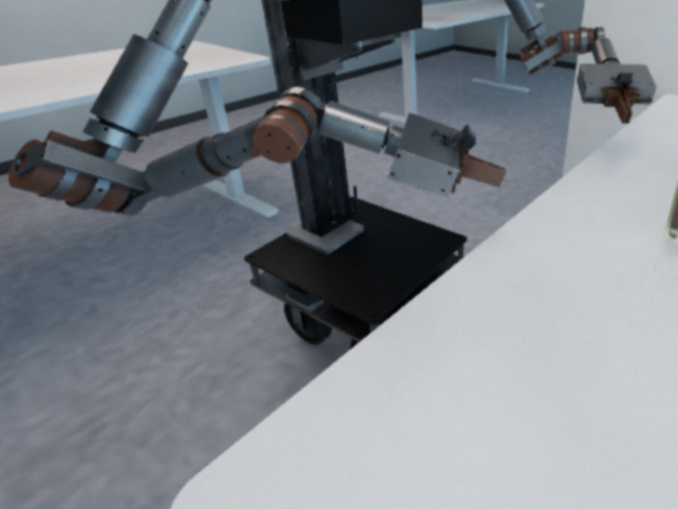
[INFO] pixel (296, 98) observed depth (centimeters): 62
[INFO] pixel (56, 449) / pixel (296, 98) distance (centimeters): 140
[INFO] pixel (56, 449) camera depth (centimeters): 163
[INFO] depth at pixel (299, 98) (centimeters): 62
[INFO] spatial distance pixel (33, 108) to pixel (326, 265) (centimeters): 104
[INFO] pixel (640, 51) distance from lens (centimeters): 130
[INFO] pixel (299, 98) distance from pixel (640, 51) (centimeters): 135
